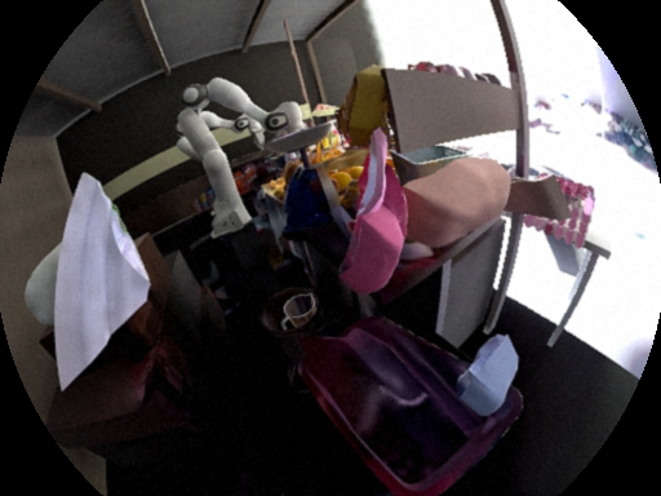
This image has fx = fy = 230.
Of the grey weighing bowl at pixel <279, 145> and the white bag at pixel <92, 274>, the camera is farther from the grey weighing bowl.
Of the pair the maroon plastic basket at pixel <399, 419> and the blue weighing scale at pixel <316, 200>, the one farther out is the blue weighing scale.
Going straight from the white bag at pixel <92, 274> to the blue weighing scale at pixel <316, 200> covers 71.9 cm.
